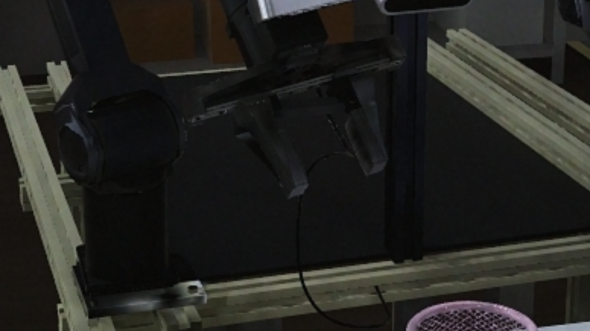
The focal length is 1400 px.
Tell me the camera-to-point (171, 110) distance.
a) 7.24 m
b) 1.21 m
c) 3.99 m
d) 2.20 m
b
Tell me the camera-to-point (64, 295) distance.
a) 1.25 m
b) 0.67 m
a
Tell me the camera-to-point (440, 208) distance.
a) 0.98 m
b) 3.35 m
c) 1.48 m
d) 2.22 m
c
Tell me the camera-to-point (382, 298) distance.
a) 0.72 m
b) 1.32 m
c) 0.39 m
b
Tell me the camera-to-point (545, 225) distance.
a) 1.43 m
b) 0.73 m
a
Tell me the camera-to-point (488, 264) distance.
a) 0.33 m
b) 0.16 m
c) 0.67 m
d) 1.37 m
d
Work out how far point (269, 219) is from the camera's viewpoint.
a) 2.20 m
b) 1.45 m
b
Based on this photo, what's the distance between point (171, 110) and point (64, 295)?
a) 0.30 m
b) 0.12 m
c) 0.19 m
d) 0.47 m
c
